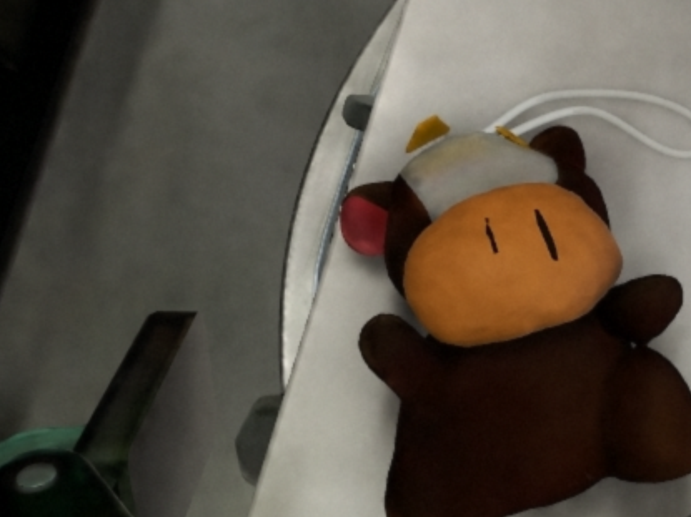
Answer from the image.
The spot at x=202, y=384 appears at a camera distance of 0.189 m.
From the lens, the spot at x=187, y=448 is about 0.182 m away.
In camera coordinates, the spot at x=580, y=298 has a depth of 0.210 m.
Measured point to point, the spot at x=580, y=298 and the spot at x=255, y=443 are 0.110 m apart.
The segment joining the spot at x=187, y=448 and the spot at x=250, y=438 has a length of 0.116 m.
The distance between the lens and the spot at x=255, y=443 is 0.297 m.
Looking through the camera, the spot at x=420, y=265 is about 0.213 m away.
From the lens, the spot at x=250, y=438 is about 0.297 m away.
